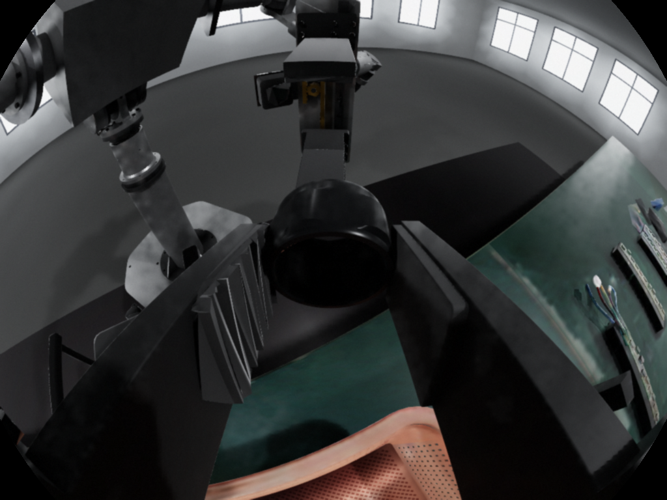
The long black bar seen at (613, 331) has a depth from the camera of 241 millimetres.
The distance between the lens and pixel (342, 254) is 99 millimetres.
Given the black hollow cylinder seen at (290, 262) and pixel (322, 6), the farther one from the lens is pixel (322, 6).
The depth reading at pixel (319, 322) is 1057 millimetres.
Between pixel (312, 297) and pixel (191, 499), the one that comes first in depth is pixel (191, 499).
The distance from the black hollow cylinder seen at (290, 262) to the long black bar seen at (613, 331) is 545 millimetres.
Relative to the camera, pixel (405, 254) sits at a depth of 63 millimetres.
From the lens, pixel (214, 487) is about 110 millimetres away.
